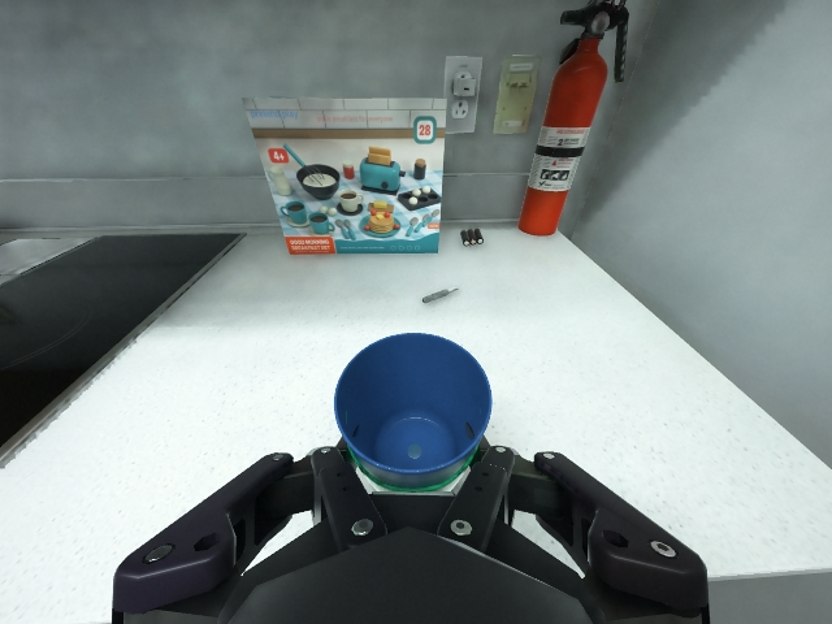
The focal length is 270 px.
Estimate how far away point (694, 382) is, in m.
0.290
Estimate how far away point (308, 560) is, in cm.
6.8
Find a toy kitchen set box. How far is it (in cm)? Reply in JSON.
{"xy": [311, 159], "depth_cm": 41.6}
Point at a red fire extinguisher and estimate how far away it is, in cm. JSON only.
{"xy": [555, 146], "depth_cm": 48.0}
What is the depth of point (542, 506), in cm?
10.8
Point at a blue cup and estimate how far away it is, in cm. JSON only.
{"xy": [394, 401], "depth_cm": 18.8}
